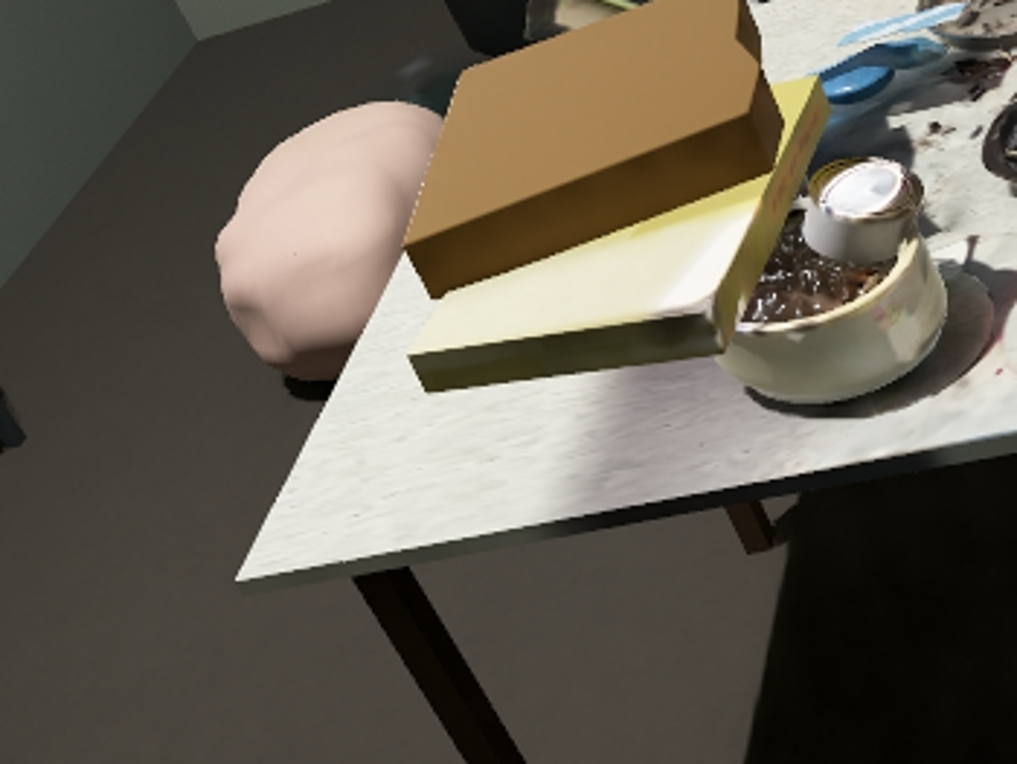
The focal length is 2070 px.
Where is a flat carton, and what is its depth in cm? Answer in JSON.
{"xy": [509, 169], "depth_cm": 180.9}
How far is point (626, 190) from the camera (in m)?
1.75
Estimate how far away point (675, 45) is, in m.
1.90
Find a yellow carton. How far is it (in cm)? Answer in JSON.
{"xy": [687, 294], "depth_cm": 164.2}
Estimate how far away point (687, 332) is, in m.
1.63
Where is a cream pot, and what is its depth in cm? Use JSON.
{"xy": [873, 347], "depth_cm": 165.2}
